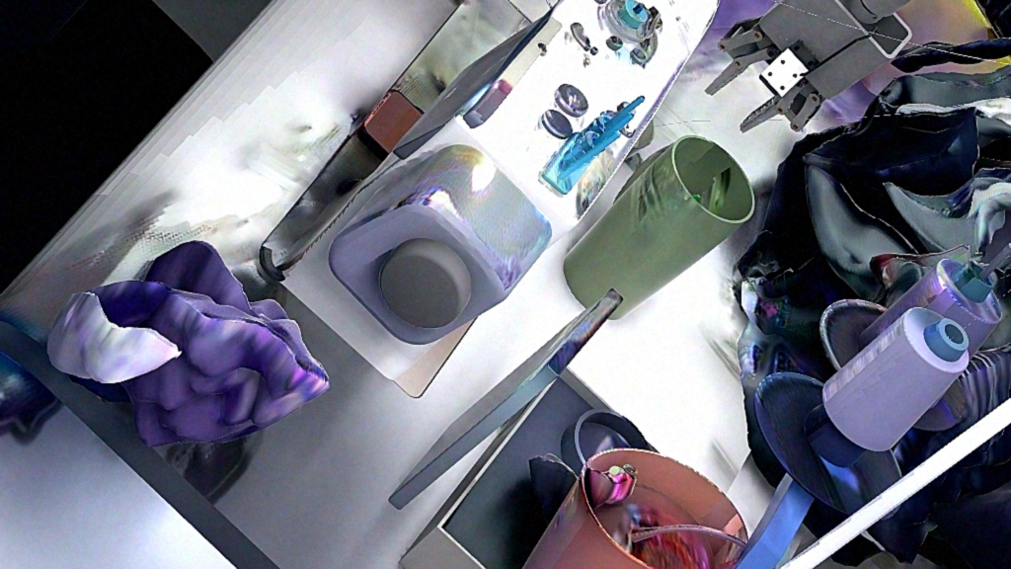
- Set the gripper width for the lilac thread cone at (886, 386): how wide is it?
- 0.06 metres
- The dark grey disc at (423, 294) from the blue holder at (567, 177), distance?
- 0.17 metres
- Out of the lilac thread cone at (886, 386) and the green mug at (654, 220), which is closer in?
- The lilac thread cone
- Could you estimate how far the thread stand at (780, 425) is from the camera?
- 2.77 metres
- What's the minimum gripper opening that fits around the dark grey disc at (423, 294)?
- 0.07 metres
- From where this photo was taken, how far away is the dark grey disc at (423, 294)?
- 2.81 metres
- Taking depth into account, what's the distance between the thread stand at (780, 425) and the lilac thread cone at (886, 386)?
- 0.10 metres
